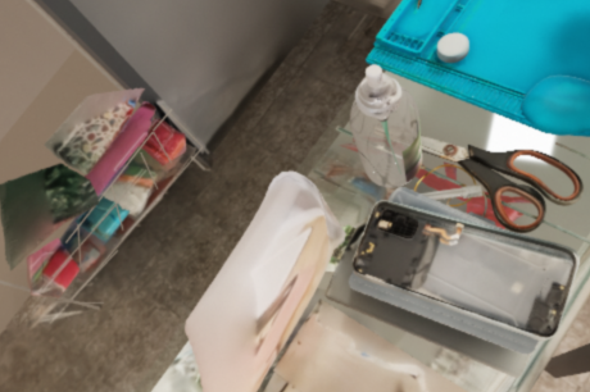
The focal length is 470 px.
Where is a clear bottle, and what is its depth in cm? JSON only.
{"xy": [387, 136], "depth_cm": 39.0}
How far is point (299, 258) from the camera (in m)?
0.406
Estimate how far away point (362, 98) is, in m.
0.371
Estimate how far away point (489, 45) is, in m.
0.503
